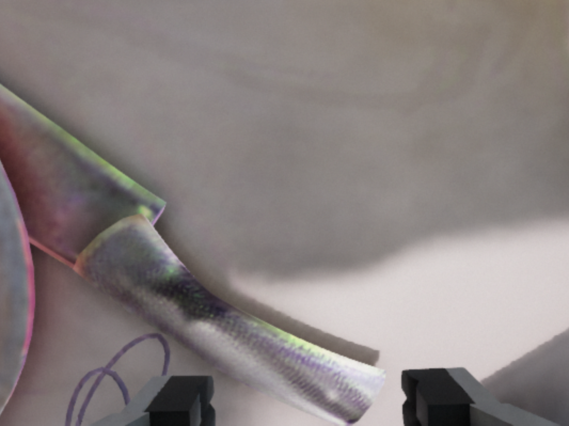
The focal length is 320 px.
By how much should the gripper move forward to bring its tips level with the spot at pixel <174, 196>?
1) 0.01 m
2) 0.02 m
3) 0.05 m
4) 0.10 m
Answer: 2
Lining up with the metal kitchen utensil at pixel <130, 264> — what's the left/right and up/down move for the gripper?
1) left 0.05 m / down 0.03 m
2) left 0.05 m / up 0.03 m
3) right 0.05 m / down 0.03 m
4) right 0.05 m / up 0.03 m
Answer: 2
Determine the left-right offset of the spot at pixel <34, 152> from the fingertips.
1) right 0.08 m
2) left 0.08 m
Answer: 2
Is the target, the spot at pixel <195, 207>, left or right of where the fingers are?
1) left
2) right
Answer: 1
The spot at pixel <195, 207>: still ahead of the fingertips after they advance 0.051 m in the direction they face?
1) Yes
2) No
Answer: 2
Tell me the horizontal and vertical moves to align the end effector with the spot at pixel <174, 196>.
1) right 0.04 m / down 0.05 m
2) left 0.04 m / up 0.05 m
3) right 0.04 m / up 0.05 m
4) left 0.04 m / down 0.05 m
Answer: 2
